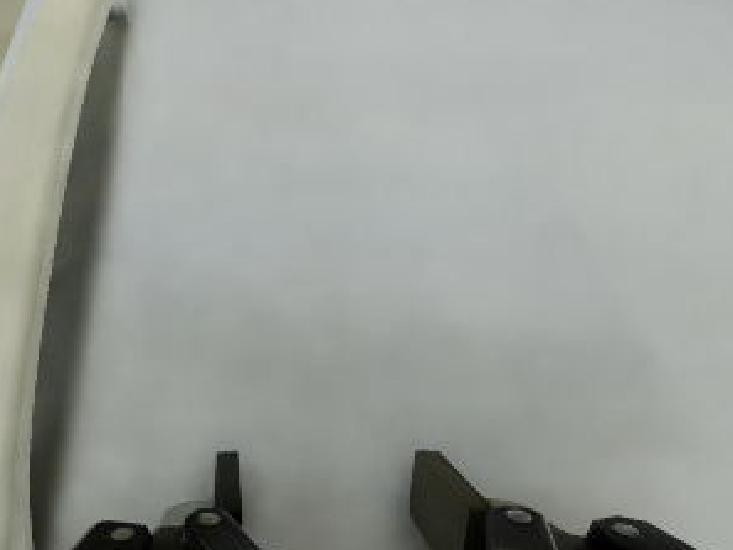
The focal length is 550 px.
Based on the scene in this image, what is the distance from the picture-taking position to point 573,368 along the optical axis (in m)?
0.222

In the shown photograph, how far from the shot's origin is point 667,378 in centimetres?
22.7

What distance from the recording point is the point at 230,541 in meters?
0.098

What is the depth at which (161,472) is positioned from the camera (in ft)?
0.510

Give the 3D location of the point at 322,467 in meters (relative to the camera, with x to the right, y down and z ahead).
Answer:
(-0.015, 0.062, 0.171)

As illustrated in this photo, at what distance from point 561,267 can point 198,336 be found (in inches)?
5.87

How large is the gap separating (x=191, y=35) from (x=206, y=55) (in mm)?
24

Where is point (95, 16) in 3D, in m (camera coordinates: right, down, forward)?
(-0.125, -0.114, 0.256)

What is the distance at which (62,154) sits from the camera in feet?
0.611

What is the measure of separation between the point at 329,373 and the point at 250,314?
0.039 metres

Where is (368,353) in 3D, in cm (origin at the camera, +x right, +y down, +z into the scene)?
(-0.2, 3.0, 20.7)

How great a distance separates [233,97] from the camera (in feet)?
1.009

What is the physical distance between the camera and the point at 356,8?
15.50 inches

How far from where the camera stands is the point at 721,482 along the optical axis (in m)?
0.201

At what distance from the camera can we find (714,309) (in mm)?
257

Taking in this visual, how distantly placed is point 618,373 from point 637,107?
17.9cm

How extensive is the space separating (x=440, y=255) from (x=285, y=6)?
0.220m

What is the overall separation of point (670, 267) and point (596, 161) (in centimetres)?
6.9
